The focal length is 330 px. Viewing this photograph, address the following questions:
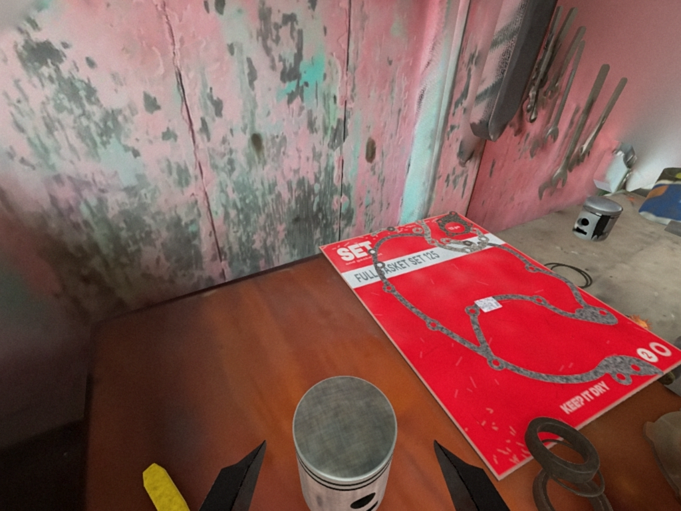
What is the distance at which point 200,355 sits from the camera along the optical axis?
292 mm

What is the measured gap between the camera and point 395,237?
0.444m

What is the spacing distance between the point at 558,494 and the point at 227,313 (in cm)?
30.0

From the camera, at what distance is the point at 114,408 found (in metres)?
0.251

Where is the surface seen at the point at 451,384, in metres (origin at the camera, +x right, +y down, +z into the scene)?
(0.091, 0.105, 0.266)

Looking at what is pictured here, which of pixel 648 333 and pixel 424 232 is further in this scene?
pixel 424 232

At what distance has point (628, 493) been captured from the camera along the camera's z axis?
20.8 centimetres

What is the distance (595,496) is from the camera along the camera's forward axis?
0.195m

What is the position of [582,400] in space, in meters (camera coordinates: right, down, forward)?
(0.190, 0.113, 0.255)

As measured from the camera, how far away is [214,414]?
249 millimetres

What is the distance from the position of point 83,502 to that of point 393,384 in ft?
0.721

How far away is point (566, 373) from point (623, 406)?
1.63 inches

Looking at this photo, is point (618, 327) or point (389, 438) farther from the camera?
point (618, 327)

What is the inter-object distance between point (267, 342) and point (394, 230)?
0.240 meters

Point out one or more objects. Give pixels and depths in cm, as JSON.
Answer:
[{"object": "yellow handled brush", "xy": [163, 482], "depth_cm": 20.5}, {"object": "red gasket pack", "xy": [482, 369], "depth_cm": 27.7}, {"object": "black oil seal", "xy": [579, 476], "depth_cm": 19.7}, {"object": "cylinder", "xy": [331, 416], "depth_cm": 17.3}]

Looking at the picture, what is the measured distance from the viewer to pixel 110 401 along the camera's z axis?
0.841 feet

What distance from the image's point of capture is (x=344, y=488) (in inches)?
6.23

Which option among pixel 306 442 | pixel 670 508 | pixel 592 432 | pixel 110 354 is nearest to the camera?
pixel 306 442
